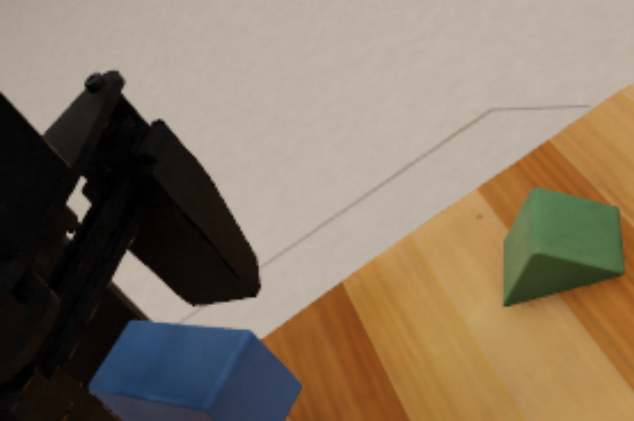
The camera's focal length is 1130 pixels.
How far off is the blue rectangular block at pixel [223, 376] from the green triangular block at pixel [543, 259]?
Roughly 10.4 cm.
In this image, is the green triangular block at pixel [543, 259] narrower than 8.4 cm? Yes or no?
Yes.
